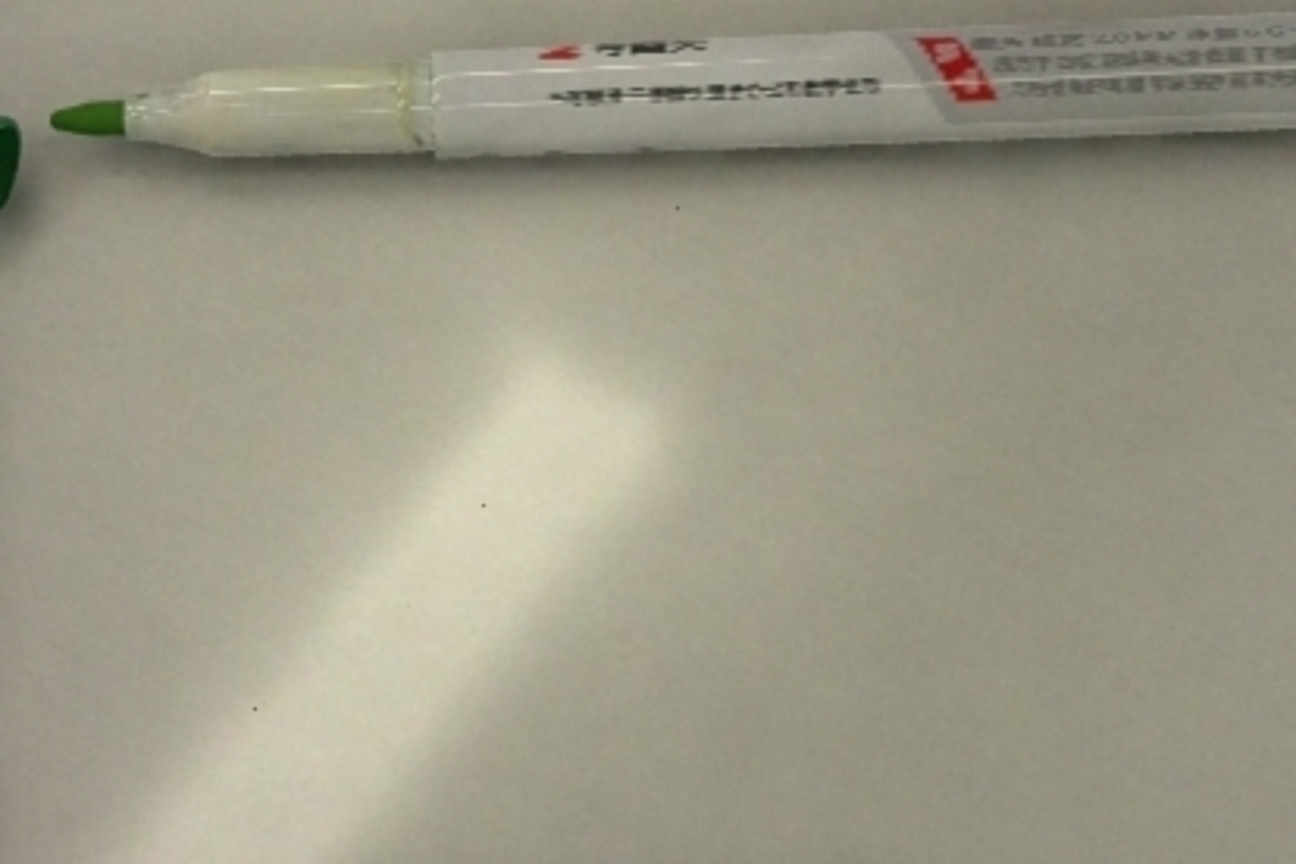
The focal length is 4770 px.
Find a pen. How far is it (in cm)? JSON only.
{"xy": [1047, 57], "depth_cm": 44.8}
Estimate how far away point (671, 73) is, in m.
0.45
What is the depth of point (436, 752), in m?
0.41
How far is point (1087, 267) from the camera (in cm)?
44.7
